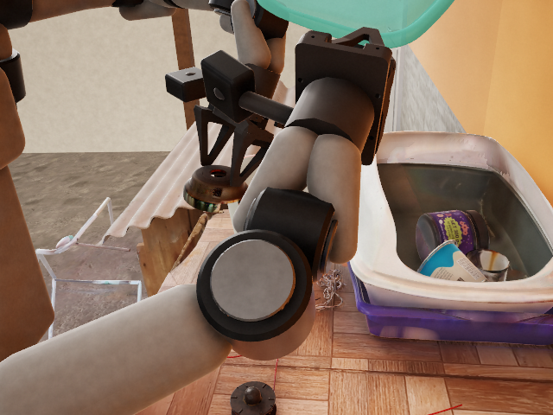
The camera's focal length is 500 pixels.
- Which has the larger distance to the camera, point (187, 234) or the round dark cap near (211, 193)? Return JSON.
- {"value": "point (187, 234)"}
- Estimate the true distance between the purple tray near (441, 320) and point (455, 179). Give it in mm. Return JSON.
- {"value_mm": 412}
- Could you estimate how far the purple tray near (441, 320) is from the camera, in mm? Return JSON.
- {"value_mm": 693}
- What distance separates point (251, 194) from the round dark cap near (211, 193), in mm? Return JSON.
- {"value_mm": 293}
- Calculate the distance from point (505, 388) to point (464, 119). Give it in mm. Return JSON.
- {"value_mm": 858}
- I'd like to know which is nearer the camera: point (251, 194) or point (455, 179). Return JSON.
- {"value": "point (251, 194)"}
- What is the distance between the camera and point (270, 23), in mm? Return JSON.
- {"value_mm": 598}
